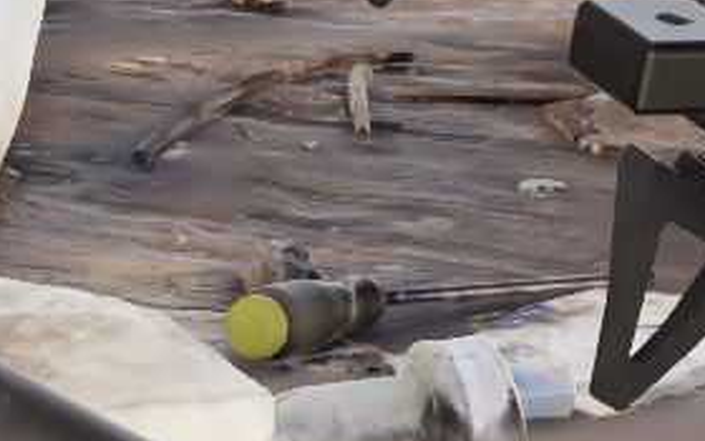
> How much distance separates the camera from point (691, 144)?
Point (691, 144) lies at roughly 7.2 feet from the camera.
> Tell me the distance between the camera and point (545, 321).
Point (545, 321) lies at roughly 6.3 feet from the camera.
> How far are point (545, 321) and point (114, 243) from each other?
Between point (545, 321) and point (114, 243), the distance is 0.6 feet.
> Compute the depth of point (61, 192) in camera coordinates.
The distance from the camera to point (61, 192) is 6.8 feet.
> Estimate the camera's range to point (114, 243).
Measured from the camera, point (114, 243) is 6.6 feet away.
> Checking: how far is point (524, 258) from my camera right now?
Point (524, 258) has a depth from the camera of 6.7 feet.
> Point (117, 192) is how far from point (691, 144)?
Point (691, 144) and point (117, 192) are 0.9 feet apart.
